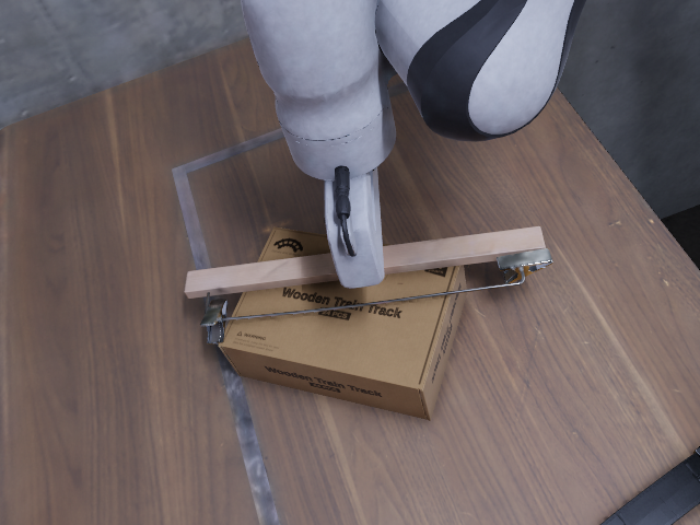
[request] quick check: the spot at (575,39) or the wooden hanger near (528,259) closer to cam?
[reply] wooden hanger near (528,259)
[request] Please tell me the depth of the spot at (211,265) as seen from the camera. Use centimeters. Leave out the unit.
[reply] 84.9
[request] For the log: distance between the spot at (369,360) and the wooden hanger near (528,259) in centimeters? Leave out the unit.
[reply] 17.3
